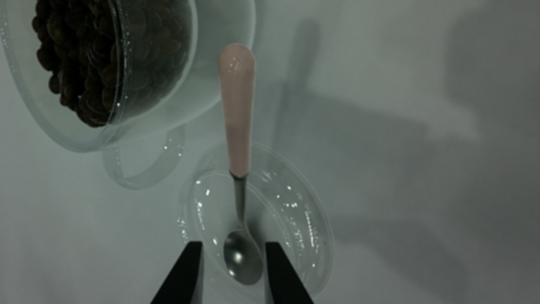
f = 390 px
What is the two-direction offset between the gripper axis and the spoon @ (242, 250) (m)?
0.003 to the right; 0.086 down
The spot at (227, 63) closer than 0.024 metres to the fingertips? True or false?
False
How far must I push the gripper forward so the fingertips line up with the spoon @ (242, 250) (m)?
0.070
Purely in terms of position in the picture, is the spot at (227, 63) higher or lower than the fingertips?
Higher
